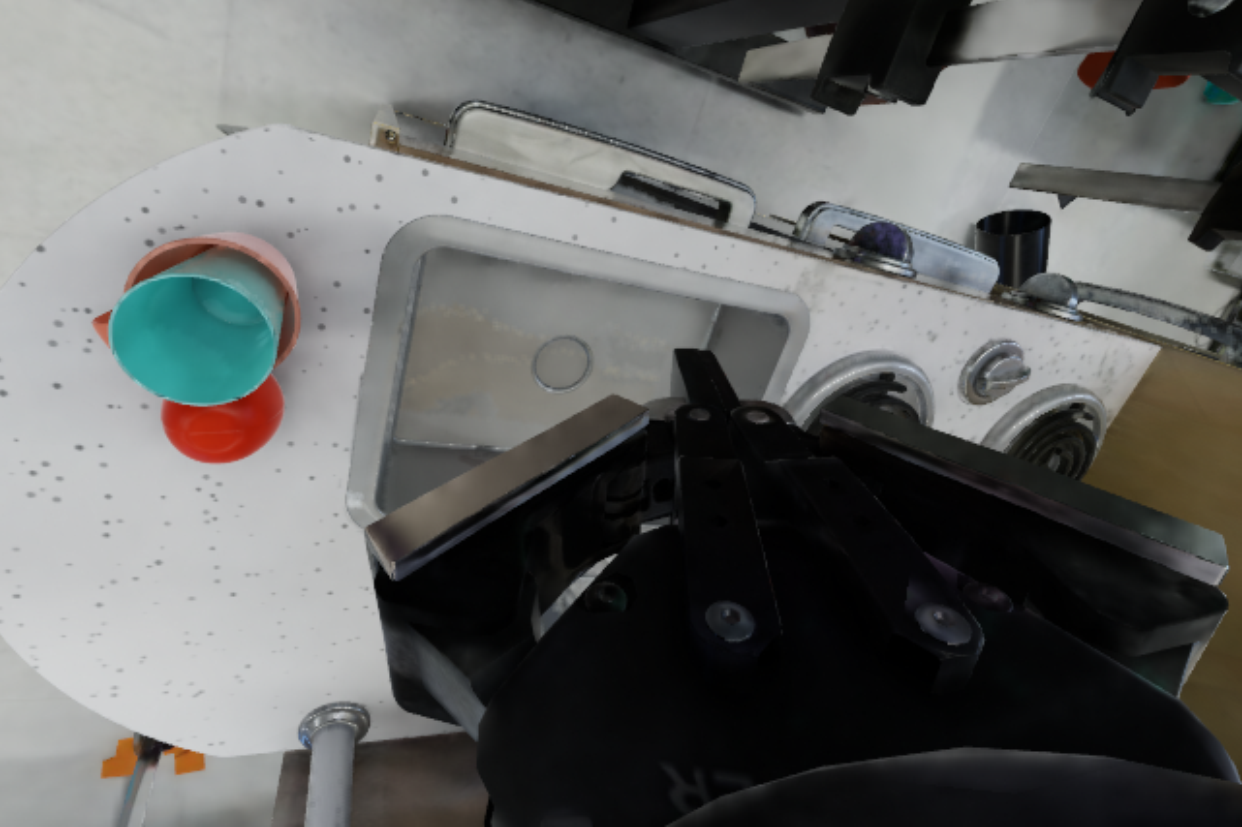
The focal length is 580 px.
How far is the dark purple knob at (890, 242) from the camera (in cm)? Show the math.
Physical span ≈ 4.1 cm
Edges: (854, 233), (912, 248)
Span in pixels = √((912 - 854)² + (248 - 233)²) = 60 px
Distance = focal length × physical span / span in pixels = 580 × 4.1 / 60 = 39.6 cm
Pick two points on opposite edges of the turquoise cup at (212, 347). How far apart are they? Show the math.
Physical span ≈ 5.0 cm
Edges: (172, 267), (238, 398)
Span in pixels = √((238 - 172)² + (398 - 267)²) = 147 px
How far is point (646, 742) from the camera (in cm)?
6.2
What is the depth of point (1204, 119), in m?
1.15
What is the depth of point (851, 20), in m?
0.22
